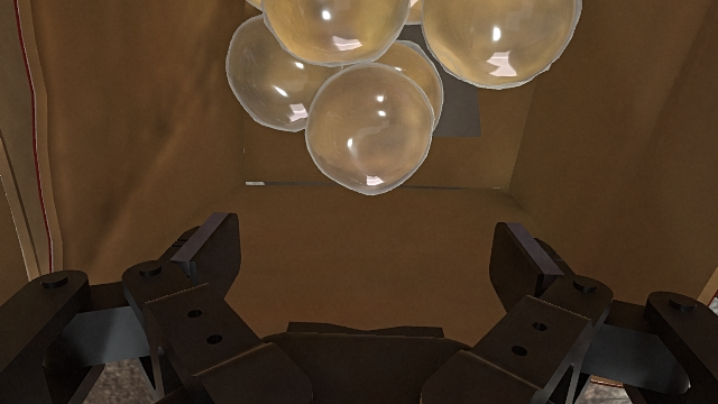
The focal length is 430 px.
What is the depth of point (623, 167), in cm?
23.9
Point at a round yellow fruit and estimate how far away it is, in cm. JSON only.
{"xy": [343, 129], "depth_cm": 23.7}
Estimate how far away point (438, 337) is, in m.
0.085
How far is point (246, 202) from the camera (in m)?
0.363
